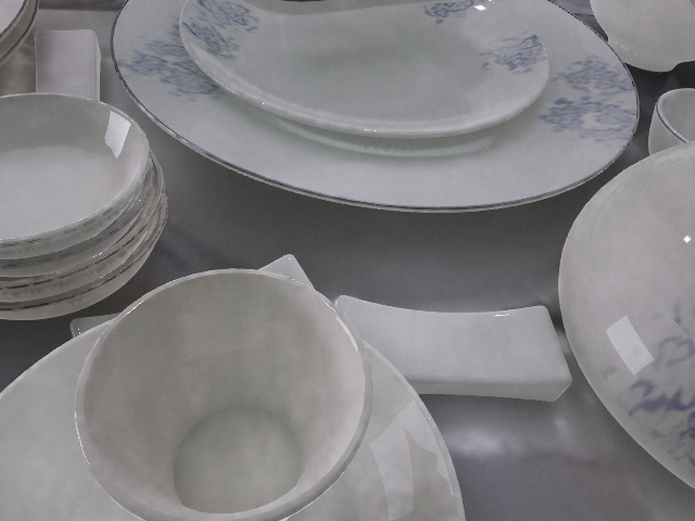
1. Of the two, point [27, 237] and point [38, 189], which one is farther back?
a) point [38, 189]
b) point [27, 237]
a)
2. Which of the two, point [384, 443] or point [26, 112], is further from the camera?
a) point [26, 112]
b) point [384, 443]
a)
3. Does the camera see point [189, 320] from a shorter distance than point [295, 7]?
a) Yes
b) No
a)
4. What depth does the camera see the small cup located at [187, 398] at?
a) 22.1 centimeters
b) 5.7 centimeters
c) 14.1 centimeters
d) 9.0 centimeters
c)
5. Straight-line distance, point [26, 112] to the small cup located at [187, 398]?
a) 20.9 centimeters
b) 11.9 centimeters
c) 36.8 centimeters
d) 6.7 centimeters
b)
